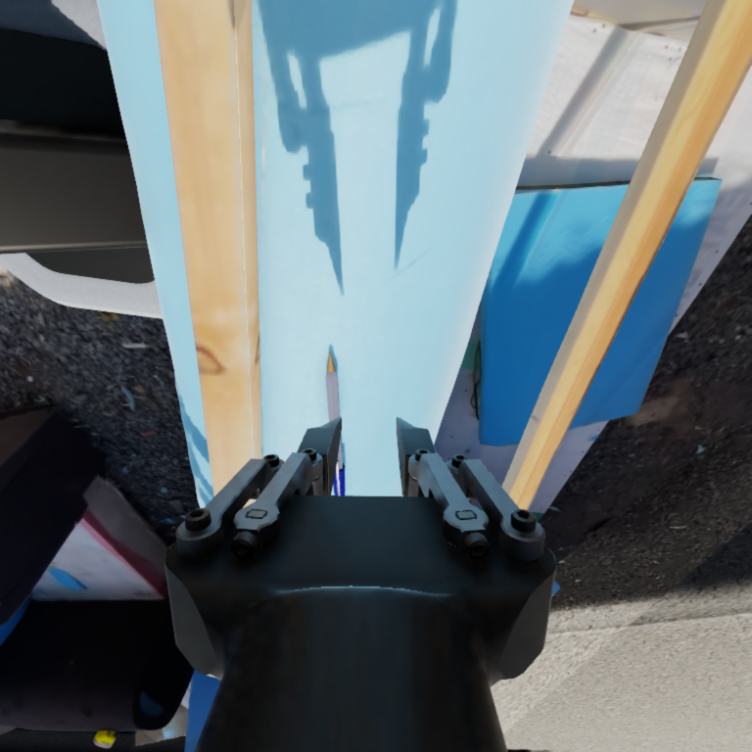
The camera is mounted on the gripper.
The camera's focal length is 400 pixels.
The gap between the jaw tips and the wooden plank @ (606, 296) is about 27.2 centimetres.
The gap between the jaw tips and the pen @ (331, 395) is about 5.3 centimetres.
The gap between the jaw tips and the spot at pixel (499, 40) is about 19.4 centimetres.
The gap between the jaw tips and the spot at pixel (448, 113) is about 15.8 centimetres.
The gap between the jaw tips and the spot at pixel (493, 14) is about 19.8 centimetres.
